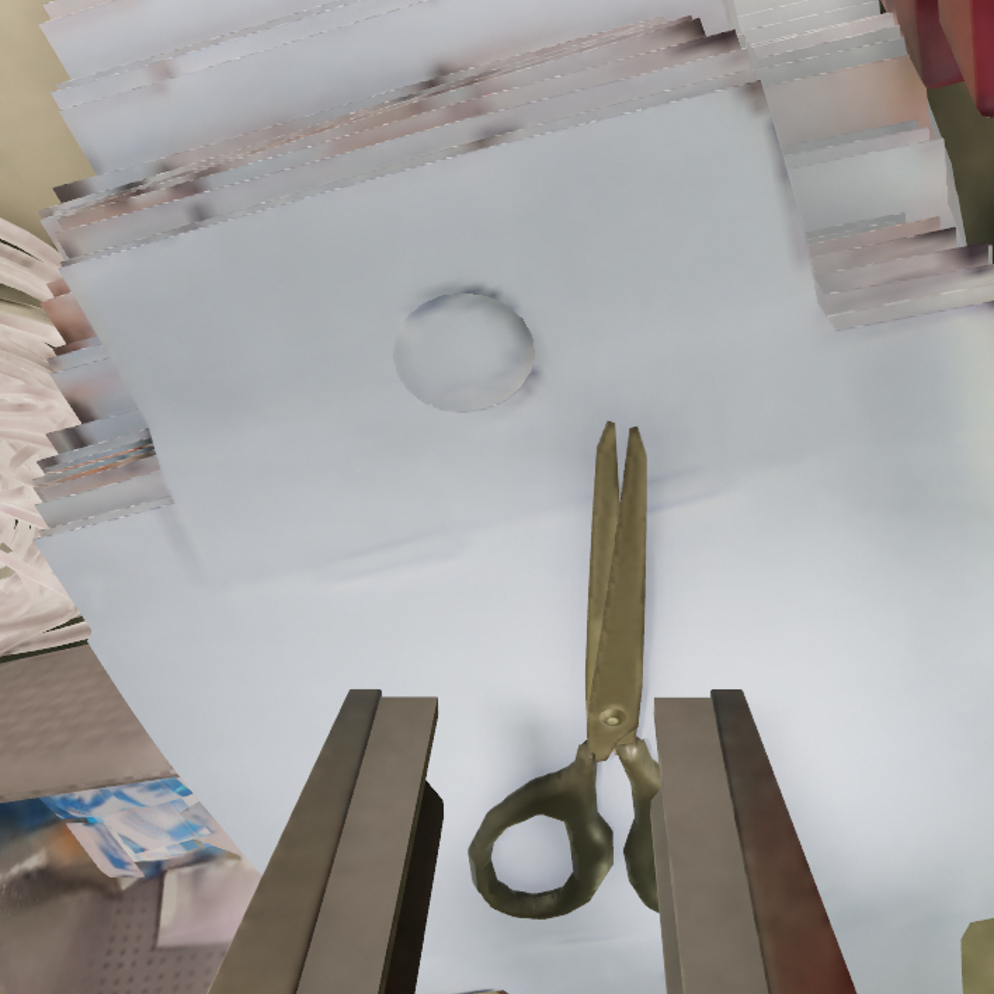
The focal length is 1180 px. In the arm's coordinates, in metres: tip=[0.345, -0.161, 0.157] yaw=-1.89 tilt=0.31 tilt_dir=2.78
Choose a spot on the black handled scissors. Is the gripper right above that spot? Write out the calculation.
Black handled scissors: pixel (553, 799)
Where the gripper would land: (560, 414)
Error right in the picture ≈ -0.002 m
Error up in the picture ≈ -0.096 m
Picture right, in the arm's axes = (cos(yaw), sin(yaw)) = (cos(-1.89), sin(-1.89)) = (-0.314, -0.949)
Picture up, in the arm's axes = (-sin(yaw), cos(yaw)) = (0.949, -0.314)
Move = error right × picture right + error up × picture up = -0.002 × (-0.314, -0.949) + (-0.096) × (0.949, -0.314) = (-0.090, 0.032) m
Goal = tip + move = (0.345, -0.161) + (-0.090, 0.032) = (0.255, -0.129) m
Distance to move = √((-0.090)² + 0.032²) = 0.096 m
Lined up (within 0.02 m)? 0.096 ≥ 0.02, so no
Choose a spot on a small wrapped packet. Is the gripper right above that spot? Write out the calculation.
Small wrapped packet: pixel (142, 833)
Where the gripper would land: (560, 414)
Error right in the picture ≈ -0.154 m
Error up in the picture ≈ -0.237 m
Picture right, in the arm's axes = (cos(yaw), sin(yaw)) = (cos(-1.89), sin(-1.89)) = (-0.314, -0.949)
Picture up, in the arm's axes = (-sin(yaw), cos(yaw)) = (0.949, -0.314)
Move = error right × picture right + error up × picture up = -0.154 × (-0.314, -0.949) + (-0.237) × (0.949, -0.314) = (-0.177, 0.221) m
Goal = tip + move = (0.345, -0.161) + (-0.177, 0.221) = (0.168, 0.060) m
Distance to move = √((-0.177)² + 0.221²) = 0.283 m
Lined up (within 0.02 m)? 0.283 ≥ 0.02, so no
